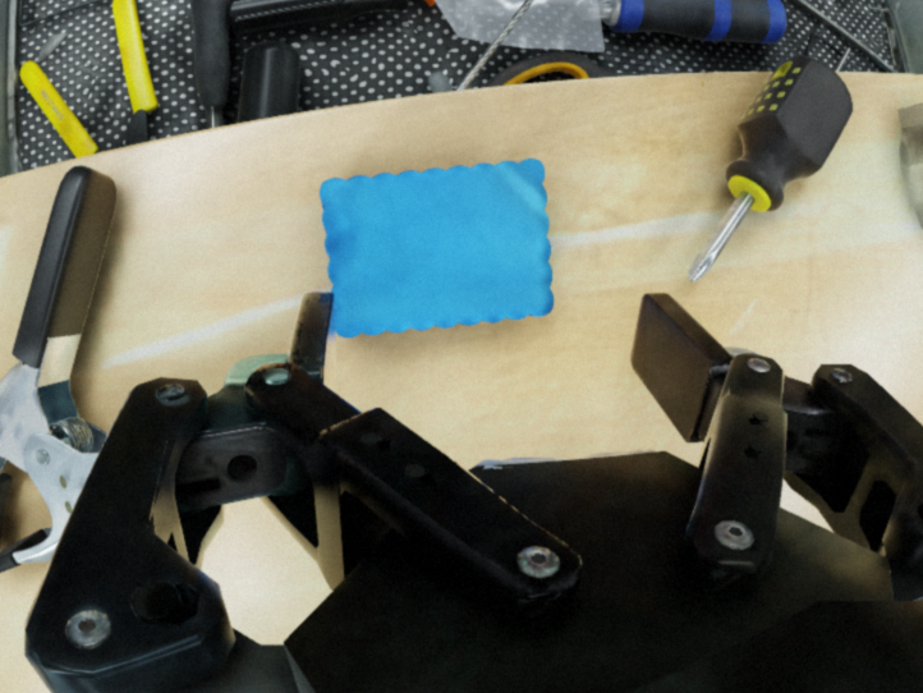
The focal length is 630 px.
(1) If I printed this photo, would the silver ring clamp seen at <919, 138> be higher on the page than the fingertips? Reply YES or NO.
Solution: YES
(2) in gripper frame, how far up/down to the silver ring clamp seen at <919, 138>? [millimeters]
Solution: 48 millimeters up
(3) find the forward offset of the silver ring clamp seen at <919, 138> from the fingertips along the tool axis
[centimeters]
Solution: around 4.6 centimeters
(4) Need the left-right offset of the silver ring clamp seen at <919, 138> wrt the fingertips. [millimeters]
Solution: 198 millimeters right
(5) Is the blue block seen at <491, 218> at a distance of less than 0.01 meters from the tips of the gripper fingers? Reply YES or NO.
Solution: NO
